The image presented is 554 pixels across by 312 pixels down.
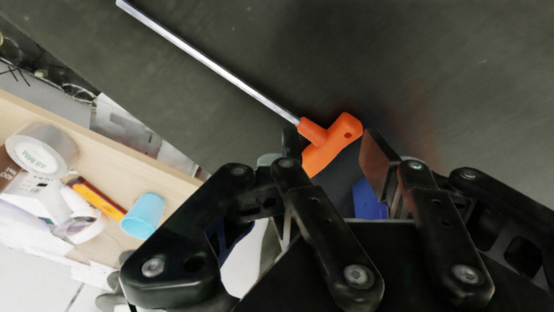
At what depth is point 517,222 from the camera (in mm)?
97

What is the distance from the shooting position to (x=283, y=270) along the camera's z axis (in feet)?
0.248

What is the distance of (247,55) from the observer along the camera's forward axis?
194mm

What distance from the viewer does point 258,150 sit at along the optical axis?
24.7 centimetres

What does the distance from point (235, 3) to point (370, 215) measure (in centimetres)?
16.9

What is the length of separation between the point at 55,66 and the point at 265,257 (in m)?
1.273

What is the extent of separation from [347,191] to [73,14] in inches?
9.41

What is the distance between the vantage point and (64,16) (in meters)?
0.191

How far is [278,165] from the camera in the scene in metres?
0.116

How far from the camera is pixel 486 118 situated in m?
0.205

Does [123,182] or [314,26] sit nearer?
[314,26]

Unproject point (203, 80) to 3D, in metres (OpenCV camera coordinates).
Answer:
(-0.051, -0.053, 0.210)

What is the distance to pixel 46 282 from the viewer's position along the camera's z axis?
943mm

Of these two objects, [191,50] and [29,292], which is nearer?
[191,50]

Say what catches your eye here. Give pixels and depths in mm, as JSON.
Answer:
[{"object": "white plastic bag", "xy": [27, 228], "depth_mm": 703}, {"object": "small blue cup", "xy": [146, 219], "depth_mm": 637}, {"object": "duct tape roll", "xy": [40, 139], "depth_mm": 560}, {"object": "white controller", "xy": [81, 209], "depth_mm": 699}, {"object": "long orange box", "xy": [116, 216], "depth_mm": 750}]

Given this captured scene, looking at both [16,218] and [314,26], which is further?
[16,218]

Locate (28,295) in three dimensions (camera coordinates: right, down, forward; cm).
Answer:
(-75.0, 42.1, 90.2)

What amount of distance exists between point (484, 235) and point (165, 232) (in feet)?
0.384
